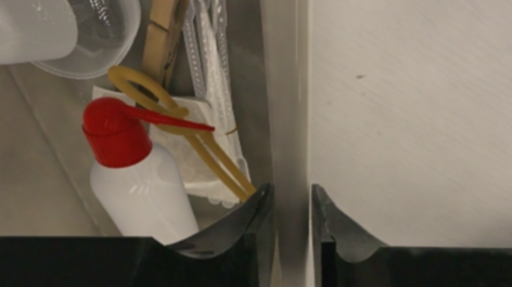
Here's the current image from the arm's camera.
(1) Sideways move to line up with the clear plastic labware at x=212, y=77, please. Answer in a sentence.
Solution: The side-to-side move that centers the gripper on the clear plastic labware at x=212, y=77 is 62 mm left.
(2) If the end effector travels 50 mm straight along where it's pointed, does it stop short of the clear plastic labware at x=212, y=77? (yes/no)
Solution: yes
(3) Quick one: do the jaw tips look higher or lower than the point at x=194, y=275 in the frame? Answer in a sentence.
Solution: The jaw tips are higher in the frame.
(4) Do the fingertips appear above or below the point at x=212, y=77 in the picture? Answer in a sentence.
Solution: The fingertips appear below the point at x=212, y=77 in the picture.
